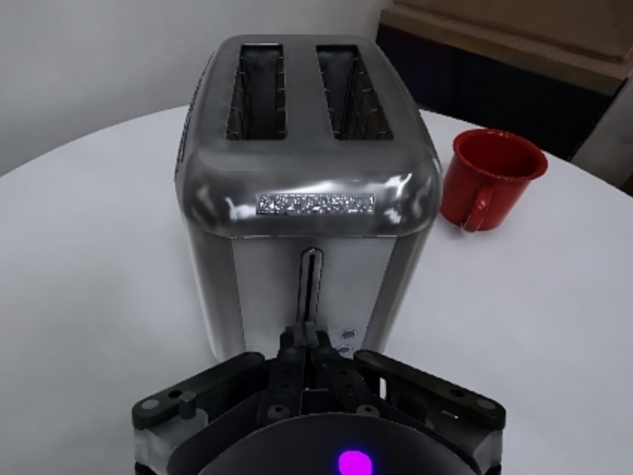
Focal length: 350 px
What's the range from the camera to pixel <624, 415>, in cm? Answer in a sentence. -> The camera is 30.0 centimeters from pixel <624, 415>.
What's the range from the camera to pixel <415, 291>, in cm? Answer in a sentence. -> The camera is 36.2 centimeters from pixel <415, 291>.
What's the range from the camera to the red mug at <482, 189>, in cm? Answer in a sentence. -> The camera is 37.2 centimeters from the red mug at <482, 189>.
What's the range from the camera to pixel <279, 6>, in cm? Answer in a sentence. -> The camera is 71.9 centimeters from pixel <279, 6>.
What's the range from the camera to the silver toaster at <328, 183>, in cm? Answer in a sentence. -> The camera is 16.6 centimeters from the silver toaster at <328, 183>.
